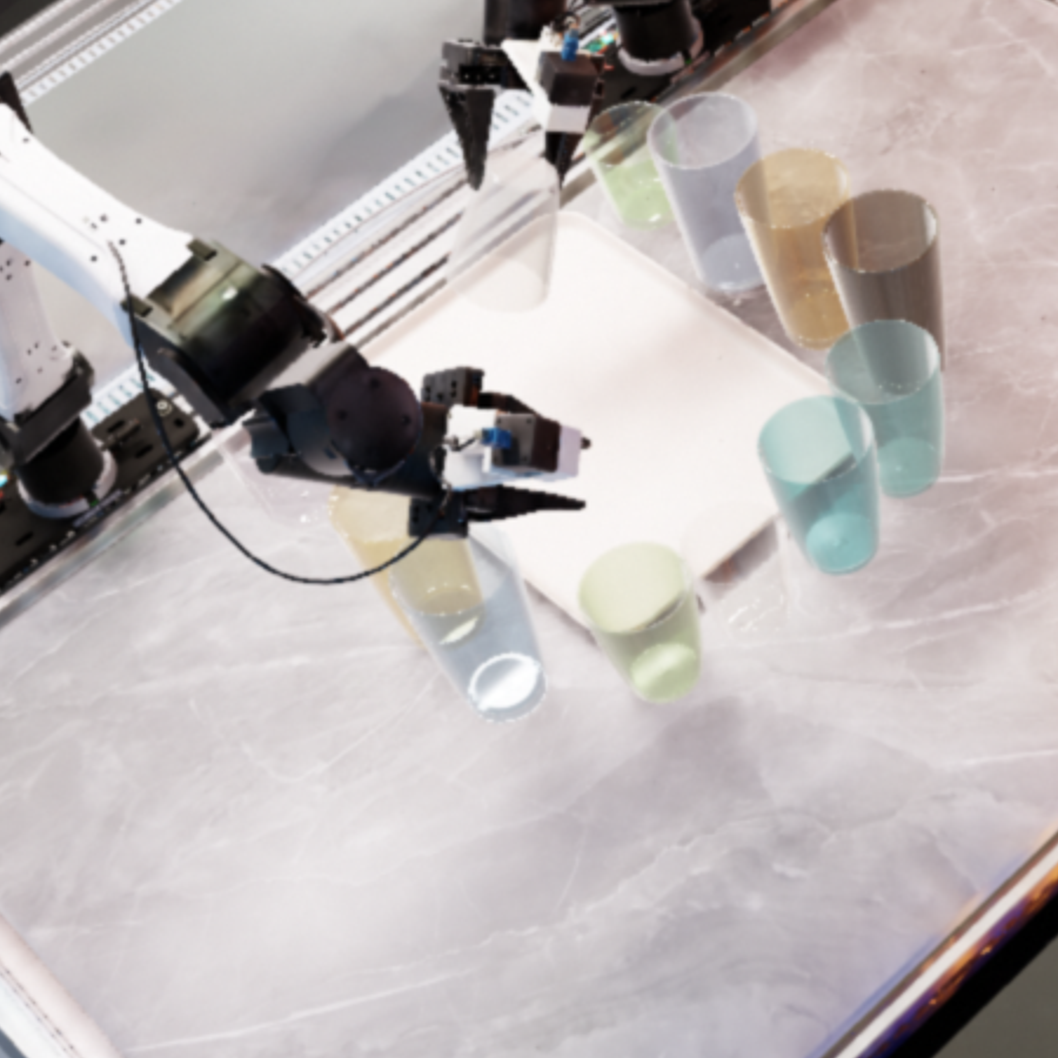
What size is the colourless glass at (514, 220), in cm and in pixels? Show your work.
Physical size ≈ 11.6 cm
Edges: (488, 309), (534, 155)
Apparent size = sqrt((534 - 488)^2 + (309 - 155)^2) = 161 px
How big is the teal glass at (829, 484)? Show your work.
Physical size ≈ 12.5 cm
Edges: (801, 400), (857, 568)
Apparent size = sqrt((857 - 801)^2 + (568 - 400)^2) = 177 px
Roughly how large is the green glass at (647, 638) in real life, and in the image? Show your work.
Physical size ≈ 11.3 cm
Edges: (623, 543), (663, 702)
Apparent size = sqrt((663 - 623)^2 + (702 - 543)^2) = 164 px
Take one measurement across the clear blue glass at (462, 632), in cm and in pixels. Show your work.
Physical size ≈ 7.3 cm
Edges: (425, 646), (531, 609)
Apparent size = sqrt((531 - 425)^2 + (646 - 609)^2) = 112 px
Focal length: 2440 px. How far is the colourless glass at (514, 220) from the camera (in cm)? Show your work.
Depth = focal length * physical size / apparent size = 2440 * 11.6 / 161 = 175.8 cm
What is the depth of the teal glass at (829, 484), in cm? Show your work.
Depth = focal length * physical size / apparent size = 2440 * 12.5 / 177 = 172.3 cm
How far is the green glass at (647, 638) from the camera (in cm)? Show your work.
Depth = focal length * physical size / apparent size = 2440 * 11.3 / 164 = 168.1 cm
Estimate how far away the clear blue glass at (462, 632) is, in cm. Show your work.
Depth = focal length * physical size / apparent size = 2440 * 7.3 / 112 = 159.0 cm
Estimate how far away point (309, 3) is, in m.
2.205
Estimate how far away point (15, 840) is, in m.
1.686
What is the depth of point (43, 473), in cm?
180.7
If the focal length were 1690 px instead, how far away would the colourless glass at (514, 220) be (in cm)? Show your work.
Depth = focal length * physical size / apparent size = 1690 * 11.6 / 161 = 121.8 cm
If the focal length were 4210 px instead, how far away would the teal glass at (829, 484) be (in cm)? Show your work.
Depth = focal length * physical size / apparent size = 4210 * 12.5 / 177 = 297.3 cm
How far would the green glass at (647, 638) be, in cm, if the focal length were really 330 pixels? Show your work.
Depth = focal length * physical size / apparent size = 330 * 11.3 / 164 = 22.7 cm
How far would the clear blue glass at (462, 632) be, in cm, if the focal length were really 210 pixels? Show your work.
Depth = focal length * physical size / apparent size = 210 * 7.3 / 112 = 13.7 cm
